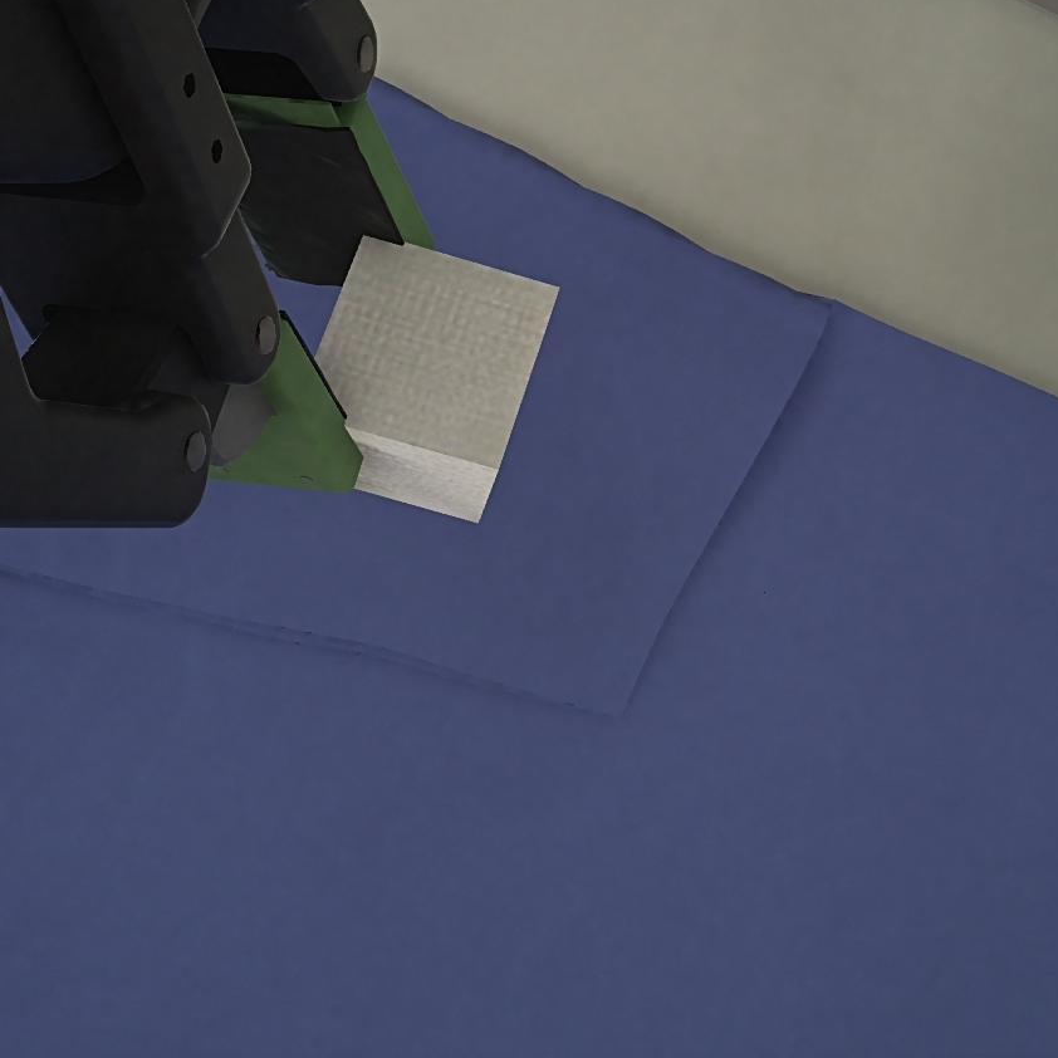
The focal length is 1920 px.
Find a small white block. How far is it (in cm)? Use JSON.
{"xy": [409, 312], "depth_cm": 25.8}
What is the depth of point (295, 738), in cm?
35.8
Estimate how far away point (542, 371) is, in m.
0.397
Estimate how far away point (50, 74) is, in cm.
17.4
